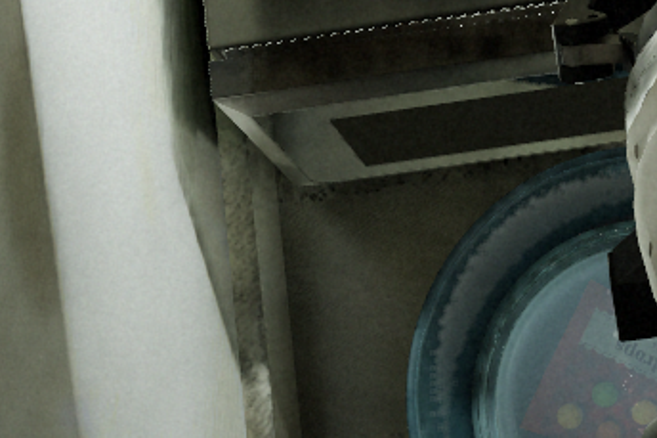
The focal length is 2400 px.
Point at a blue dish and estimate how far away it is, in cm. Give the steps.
Location: (505, 238)
Edge pixels: (407, 420), (606, 149)
Size in the image = sqrt((606 - 407)^2 + (420 - 149)^2) = 336 px
True size: about 20.2 cm
Depth = focal length * true size / size in the image = 2400 * 20.2 / 336 = 144.3 cm
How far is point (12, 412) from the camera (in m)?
0.961
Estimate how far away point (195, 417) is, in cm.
131.8
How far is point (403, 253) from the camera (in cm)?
158.5
